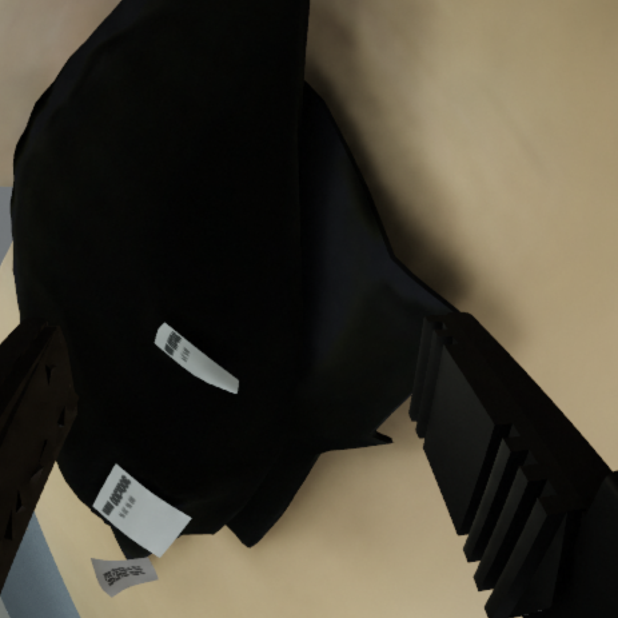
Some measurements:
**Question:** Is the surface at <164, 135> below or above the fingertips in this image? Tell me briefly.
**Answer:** In the image, the surface at <164, 135> is above the fingertips.

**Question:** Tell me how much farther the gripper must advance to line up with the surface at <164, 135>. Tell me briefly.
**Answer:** 142 millimetres in the pointing direction.

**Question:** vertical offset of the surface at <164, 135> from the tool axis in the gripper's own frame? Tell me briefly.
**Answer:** 18 millimetres up in the tool frame.

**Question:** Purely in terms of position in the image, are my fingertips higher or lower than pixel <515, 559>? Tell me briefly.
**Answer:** In the image, the fingertips appear higher than pixel <515, 559>.

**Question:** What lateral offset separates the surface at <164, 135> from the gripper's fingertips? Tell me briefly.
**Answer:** Roughly 33 millimetres left for the surface at <164, 135>.

